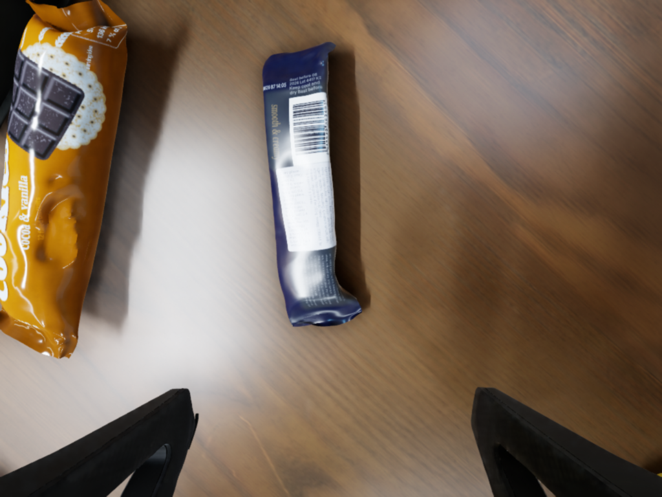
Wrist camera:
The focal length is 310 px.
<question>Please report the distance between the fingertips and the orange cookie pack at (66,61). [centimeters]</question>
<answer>Approximately 18 cm.</answer>
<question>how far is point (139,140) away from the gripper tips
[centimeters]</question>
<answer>Approximately 18 cm.</answer>
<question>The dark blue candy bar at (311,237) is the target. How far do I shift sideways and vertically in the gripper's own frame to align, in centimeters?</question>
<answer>1 cm left, then 3 cm up.</answer>
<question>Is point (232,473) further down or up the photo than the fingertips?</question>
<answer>Down.</answer>
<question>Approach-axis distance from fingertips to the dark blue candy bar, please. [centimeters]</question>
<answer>Approximately 7 cm.</answer>
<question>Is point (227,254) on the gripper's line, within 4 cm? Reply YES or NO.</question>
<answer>NO.</answer>
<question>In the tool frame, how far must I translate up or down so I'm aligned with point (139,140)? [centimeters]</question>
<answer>8 cm up.</answer>
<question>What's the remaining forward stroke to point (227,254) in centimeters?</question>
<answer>Approximately 10 cm.</answer>
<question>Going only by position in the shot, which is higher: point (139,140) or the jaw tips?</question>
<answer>Point (139,140).</answer>
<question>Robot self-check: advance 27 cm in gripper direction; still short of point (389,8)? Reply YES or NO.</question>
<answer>NO.</answer>
